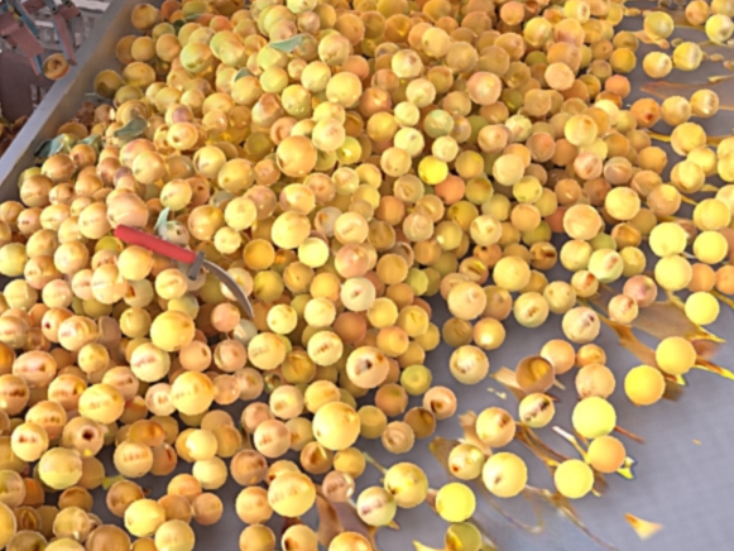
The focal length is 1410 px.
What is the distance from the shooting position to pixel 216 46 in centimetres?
170.8

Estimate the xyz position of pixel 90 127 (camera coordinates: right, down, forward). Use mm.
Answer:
(-340, -183, 1712)

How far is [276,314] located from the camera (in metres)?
1.478

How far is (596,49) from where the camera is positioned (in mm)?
1902

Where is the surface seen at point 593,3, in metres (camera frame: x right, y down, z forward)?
(0.304, -0.368, 1.933)

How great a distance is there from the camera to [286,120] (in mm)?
1613

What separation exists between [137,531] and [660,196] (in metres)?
0.746

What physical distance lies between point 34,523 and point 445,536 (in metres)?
0.402

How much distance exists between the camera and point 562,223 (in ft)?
5.549

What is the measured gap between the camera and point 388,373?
1.518 meters

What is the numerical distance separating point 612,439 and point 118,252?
55.8 cm

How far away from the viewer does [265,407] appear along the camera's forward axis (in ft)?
4.810

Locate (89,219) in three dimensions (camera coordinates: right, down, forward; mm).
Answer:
(-298, -60, 1494)

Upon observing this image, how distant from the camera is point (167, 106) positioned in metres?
1.674

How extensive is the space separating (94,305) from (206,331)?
0.125m

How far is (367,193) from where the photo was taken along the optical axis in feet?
5.189
